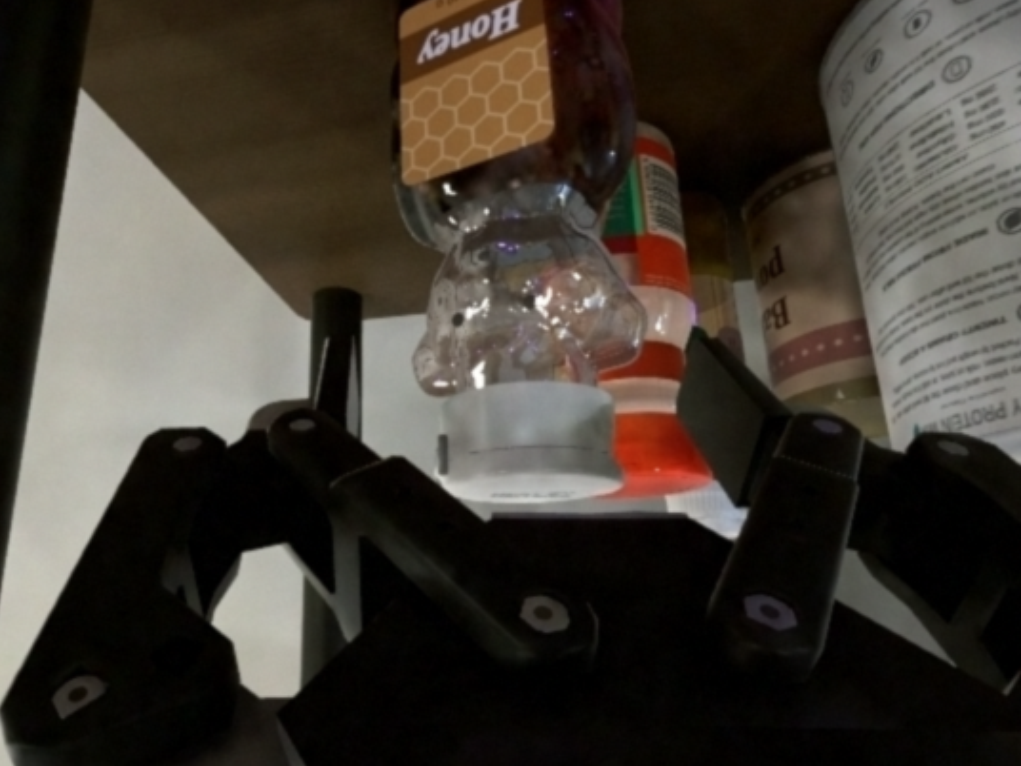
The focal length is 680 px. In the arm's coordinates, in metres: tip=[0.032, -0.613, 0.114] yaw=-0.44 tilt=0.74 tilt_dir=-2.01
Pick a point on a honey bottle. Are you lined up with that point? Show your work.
Honey bottle: pixel (477, 8)
Where the gripper would land if it went straight down: (510, 253)
Error right in the image ≈ -0.010 m
Error up in the image ≈ 0.031 m
Image right, in the arm's axes = (cos(yaw), sin(yaw)) = (cos(-0.44), sin(-0.44)) = (0.905, -0.426)
Image up, in the arm's axes = (-sin(yaw), cos(yaw)) = (0.426, 0.905)
Move = error right × image right + error up × image up = -0.010 × (0.905, -0.426) + 0.031 × (0.426, 0.905) = (0.004, 0.032) m
Goal = tip + move = (0.032, -0.613) + (0.004, 0.032) = (0.036, -0.581) m
Length of the move = √(0.004² + 0.032²) = 0.032 m
Lined up (within 0.02 m)? 0.032 ≥ 0.02, so no
